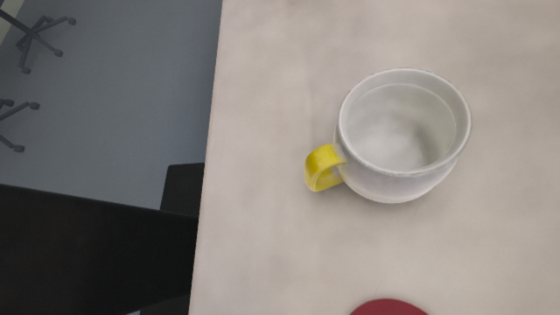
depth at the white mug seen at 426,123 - 0.215 meters
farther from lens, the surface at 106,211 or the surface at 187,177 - the surface at 187,177
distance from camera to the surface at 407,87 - 0.188 meters
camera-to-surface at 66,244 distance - 0.243 meters
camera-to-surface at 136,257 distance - 0.319 meters
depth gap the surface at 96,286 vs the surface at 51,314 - 0.042 meters
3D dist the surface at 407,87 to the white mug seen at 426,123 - 0.049 meters
